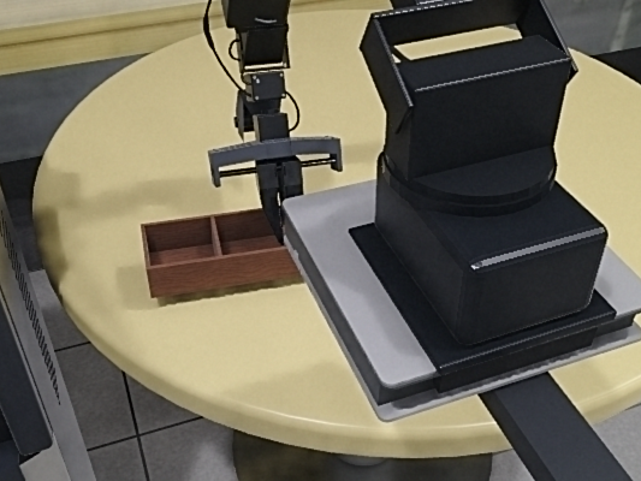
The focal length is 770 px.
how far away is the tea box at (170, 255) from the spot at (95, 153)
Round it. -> 30 centimeters or so.
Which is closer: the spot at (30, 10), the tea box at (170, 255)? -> The tea box at (170, 255) is in front.
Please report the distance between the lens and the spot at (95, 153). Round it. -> Its depth is about 112 centimeters.
